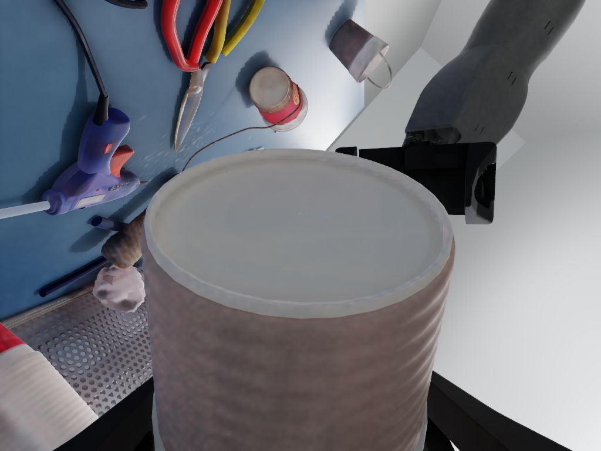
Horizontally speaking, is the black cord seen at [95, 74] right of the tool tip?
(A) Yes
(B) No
(B) No
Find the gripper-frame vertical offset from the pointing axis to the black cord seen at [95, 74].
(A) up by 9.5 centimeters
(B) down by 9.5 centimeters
(A) up by 9.5 centimeters
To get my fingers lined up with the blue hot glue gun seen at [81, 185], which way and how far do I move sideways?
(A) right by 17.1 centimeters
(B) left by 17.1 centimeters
(B) left by 17.1 centimeters
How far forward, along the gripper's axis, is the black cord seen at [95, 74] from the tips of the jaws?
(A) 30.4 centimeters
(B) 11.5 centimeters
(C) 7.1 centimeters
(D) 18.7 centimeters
(D) 18.7 centimeters
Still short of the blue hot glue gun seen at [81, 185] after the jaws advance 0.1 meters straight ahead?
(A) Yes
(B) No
(A) Yes
